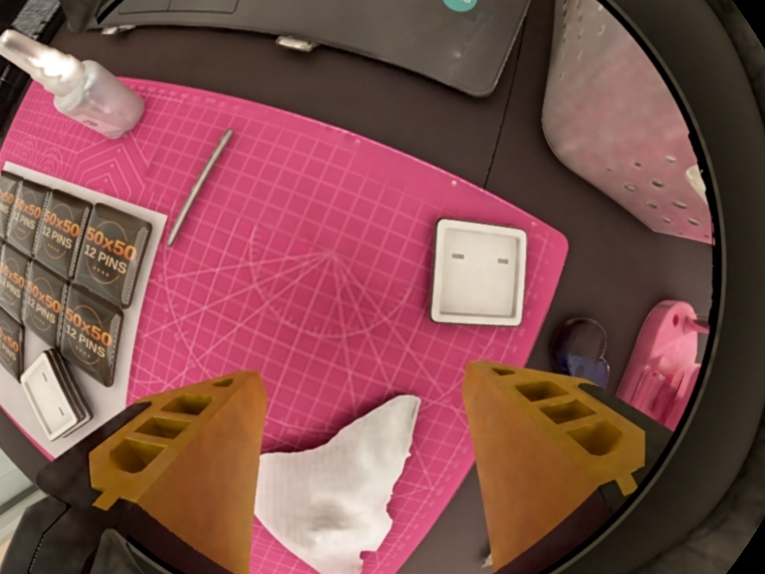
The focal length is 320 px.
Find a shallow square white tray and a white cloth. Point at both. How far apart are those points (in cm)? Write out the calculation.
Shallow square white tray: at (460, 257), depth ≈ 15.1 cm
White cloth: at (344, 521), depth ≈ 13.6 cm
Offset across the image ≈ 14.8 cm
Depth offset = 15.1 − 13.6 = 1.5 cm
Straight-line distance = √(offset across the image² + depth offset²) = √(14.8² + 1.5²) = 14.9 cm
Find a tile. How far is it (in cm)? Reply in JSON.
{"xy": [11, 353], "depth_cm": 14.0}
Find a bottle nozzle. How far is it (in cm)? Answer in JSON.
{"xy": [67, 71], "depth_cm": 8.5}
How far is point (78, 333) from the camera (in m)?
0.142
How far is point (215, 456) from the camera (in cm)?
6.0
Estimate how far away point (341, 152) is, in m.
0.152
